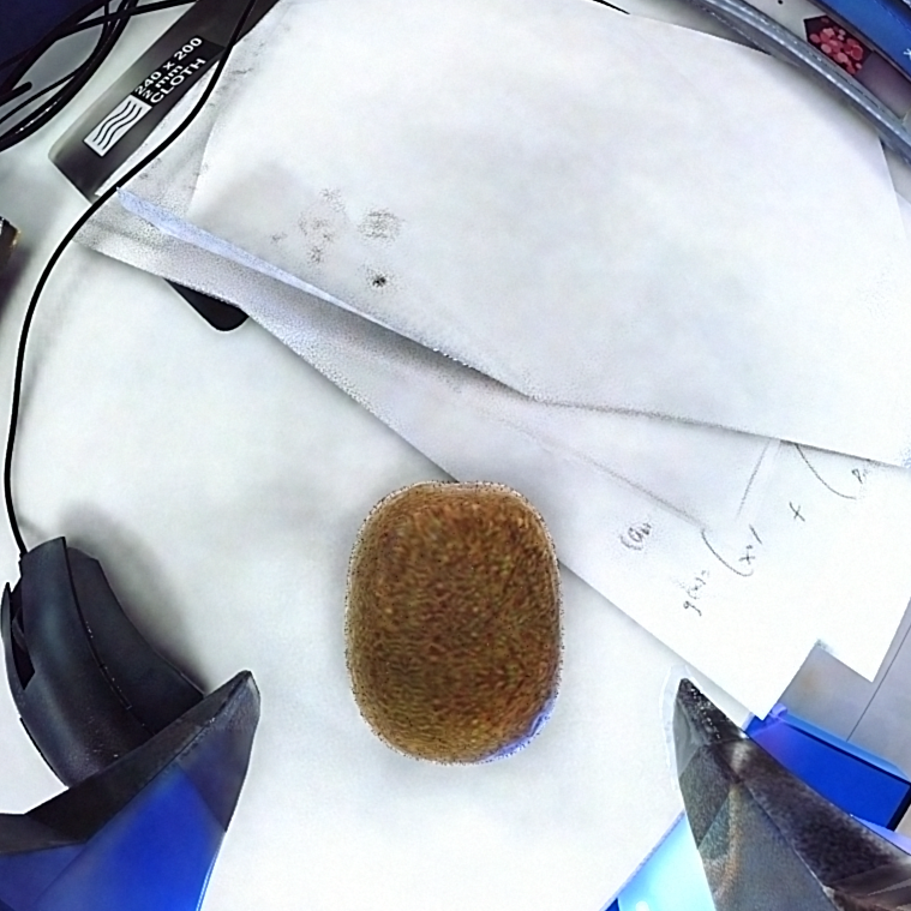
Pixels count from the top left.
The gap from the gripper tips to the white paper at (787,297) is around 0.170 m.
I need to move sideways to line up with the spot at (58,613), and the move is 0.131 m left.
With respect to the gripper tips, the lateral displacement of the spot at (615,565) is 0.043 m right.
